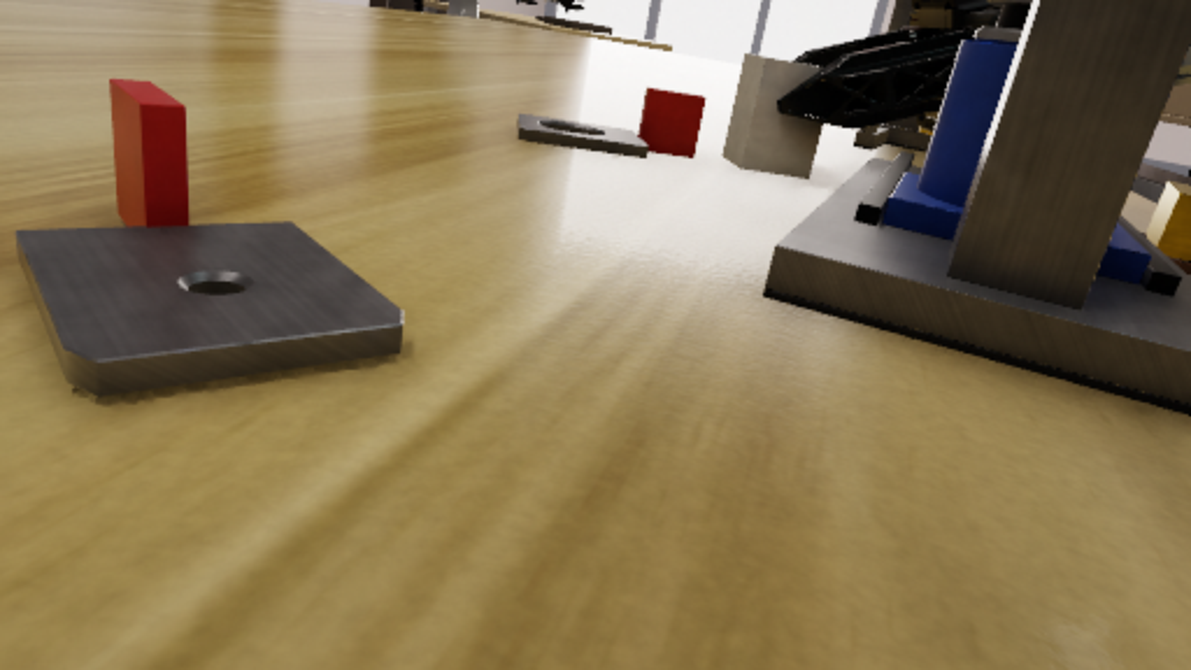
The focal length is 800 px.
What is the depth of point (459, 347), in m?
0.13
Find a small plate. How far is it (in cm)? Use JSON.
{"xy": [145, 271], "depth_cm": 12.1}
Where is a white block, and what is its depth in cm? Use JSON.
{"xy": [761, 89], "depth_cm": 32.6}
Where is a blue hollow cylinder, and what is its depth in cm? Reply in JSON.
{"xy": [1013, 266], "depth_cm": 16.4}
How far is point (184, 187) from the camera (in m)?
0.14
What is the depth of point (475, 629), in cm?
7.2
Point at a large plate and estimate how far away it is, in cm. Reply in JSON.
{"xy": [659, 129], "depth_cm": 34.1}
